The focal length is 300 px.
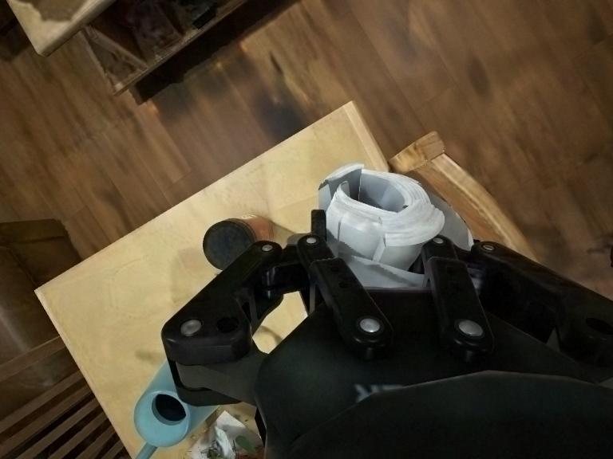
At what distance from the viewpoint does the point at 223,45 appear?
48.64 inches

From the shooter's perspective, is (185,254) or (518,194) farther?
(518,194)

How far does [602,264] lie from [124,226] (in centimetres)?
199.7

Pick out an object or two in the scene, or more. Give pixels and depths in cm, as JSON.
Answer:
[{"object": "dining chair", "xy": [27, 430], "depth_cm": 69.3}]

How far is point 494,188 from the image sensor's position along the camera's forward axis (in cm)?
115.6

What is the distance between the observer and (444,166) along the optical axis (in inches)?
15.25

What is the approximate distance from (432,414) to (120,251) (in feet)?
2.195

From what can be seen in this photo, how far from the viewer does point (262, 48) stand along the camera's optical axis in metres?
1.215

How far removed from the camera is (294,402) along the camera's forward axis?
6.4 cm

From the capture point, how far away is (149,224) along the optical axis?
0.571m

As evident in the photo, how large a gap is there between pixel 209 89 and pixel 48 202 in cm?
96.7

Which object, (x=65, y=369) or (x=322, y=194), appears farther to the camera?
(x=65, y=369)

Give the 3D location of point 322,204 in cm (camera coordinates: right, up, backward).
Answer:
(0.9, 1.4, -16.3)

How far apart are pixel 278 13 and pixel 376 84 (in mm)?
488

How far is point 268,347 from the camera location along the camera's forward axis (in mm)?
566

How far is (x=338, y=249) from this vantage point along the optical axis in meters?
0.143

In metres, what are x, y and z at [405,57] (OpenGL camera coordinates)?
(0.382, 0.661, -1.146)
